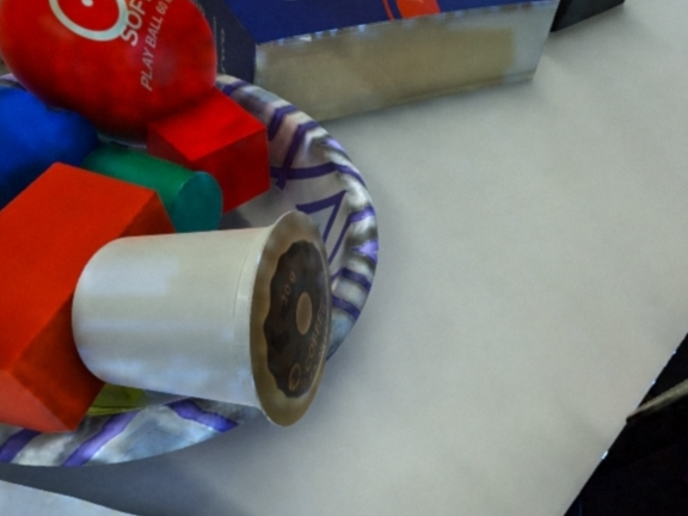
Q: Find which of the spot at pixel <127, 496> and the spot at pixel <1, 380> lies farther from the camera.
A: The spot at pixel <127, 496>
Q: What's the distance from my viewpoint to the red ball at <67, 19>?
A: 15.5 cm
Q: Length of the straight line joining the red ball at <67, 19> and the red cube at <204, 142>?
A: 4.5 cm
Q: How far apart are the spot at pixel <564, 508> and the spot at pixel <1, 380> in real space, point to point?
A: 16.5 cm
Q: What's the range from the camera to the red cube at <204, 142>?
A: 17.4 cm
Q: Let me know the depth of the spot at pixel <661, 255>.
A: 23.9 cm
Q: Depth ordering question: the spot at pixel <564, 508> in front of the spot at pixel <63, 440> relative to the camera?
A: No
